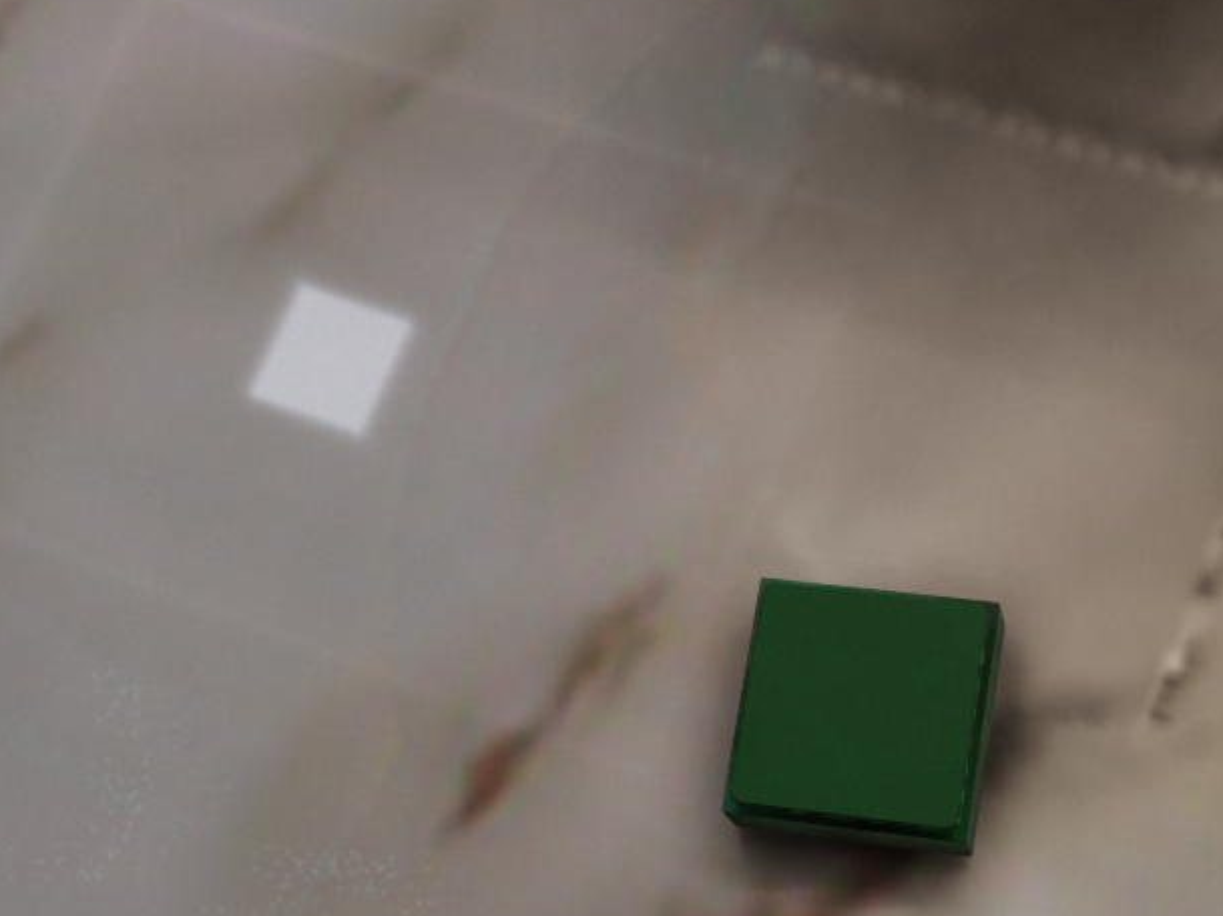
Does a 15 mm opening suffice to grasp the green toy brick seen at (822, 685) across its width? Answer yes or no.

No.

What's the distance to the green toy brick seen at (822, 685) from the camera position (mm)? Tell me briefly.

I'd estimate 267 mm.

